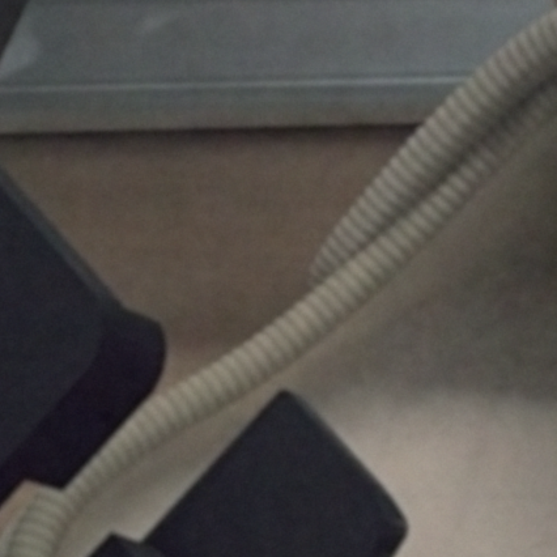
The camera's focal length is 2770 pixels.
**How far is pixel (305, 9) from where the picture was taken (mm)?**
564

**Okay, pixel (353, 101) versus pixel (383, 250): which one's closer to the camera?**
pixel (383, 250)

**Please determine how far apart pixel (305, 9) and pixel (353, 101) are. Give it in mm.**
29

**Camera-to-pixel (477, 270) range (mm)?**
478

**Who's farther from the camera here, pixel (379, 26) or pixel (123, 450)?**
pixel (379, 26)

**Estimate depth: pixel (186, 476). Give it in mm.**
450

